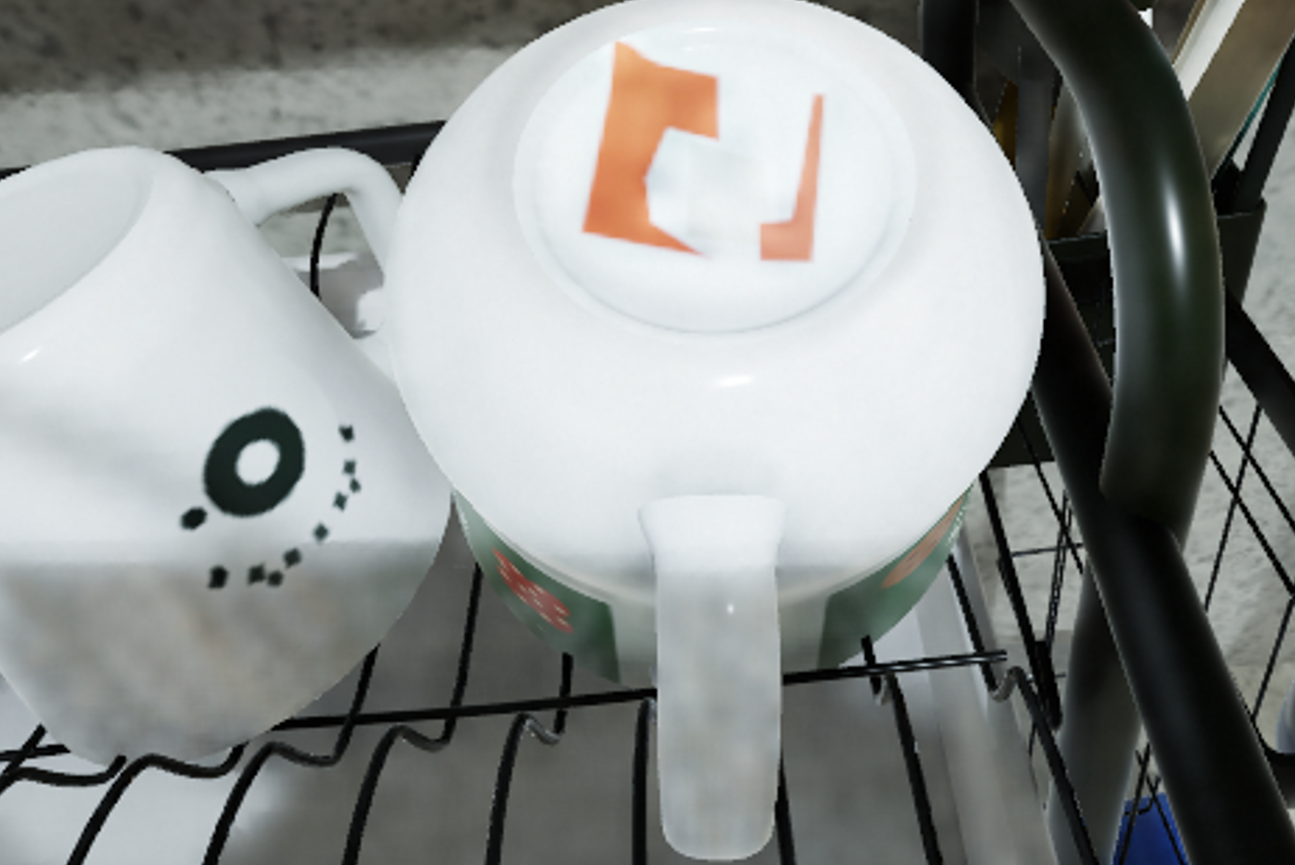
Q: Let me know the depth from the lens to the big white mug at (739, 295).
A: 175 mm
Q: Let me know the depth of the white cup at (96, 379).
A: 184 mm
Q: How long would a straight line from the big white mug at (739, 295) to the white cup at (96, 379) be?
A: 103 mm
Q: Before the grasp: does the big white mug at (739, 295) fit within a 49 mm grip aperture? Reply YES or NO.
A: NO
